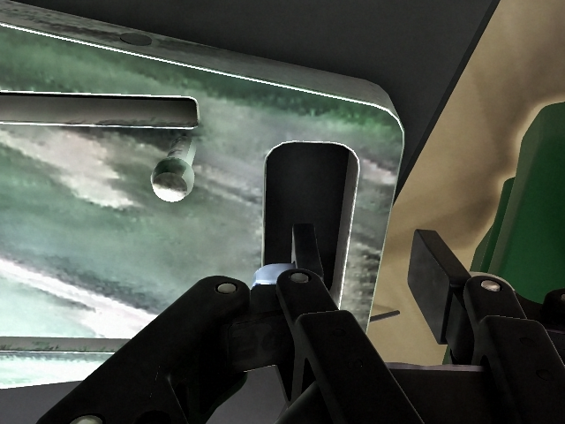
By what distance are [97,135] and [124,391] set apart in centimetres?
9.2

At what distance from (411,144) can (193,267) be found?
0.09m

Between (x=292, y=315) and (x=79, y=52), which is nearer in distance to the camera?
(x=292, y=315)

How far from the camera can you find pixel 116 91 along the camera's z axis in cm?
14.3

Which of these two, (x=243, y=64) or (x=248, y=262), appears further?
(x=248, y=262)

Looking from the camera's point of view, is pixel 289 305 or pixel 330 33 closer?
pixel 289 305

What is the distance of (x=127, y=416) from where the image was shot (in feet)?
0.26

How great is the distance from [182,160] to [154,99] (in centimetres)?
4.3

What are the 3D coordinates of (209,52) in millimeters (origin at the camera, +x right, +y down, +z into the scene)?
(-22, -49, 150)

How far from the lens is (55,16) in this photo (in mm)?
145

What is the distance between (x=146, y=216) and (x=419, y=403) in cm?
11.4

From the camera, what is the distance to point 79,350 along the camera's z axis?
8.33 inches

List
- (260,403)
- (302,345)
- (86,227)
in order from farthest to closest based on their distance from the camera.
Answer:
(260,403) → (86,227) → (302,345)

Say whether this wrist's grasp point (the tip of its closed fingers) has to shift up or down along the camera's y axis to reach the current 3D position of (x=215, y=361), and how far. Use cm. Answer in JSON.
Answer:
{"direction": "down", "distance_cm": 2.3}

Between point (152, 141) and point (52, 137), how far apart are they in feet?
0.10

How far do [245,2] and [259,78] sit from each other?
2.8 cm

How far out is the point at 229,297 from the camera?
0.11 metres

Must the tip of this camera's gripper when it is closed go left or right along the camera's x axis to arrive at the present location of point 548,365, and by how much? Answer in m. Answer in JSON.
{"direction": "right", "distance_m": 0.021}

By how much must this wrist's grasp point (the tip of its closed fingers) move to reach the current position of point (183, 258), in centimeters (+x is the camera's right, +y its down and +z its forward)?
(-6.4, 0.3, 0.9)

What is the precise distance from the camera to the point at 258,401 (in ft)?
0.87

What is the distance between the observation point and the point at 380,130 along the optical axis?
15.1 centimetres

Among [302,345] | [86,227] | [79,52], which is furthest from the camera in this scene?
[86,227]

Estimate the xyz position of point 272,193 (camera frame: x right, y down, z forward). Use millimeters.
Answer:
(-4, -7, 190)

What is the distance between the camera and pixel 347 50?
159 mm

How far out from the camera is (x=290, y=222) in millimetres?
198

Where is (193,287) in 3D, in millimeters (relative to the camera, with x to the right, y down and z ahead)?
(-21, 18, 116)

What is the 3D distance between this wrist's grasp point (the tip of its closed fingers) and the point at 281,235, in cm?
4.2
